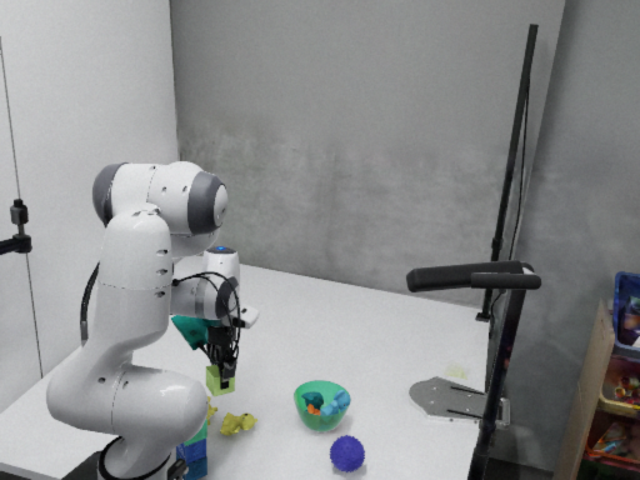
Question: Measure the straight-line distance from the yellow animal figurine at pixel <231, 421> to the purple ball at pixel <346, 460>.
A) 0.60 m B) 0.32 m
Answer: B

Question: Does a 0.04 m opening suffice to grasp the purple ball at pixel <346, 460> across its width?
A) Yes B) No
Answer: B

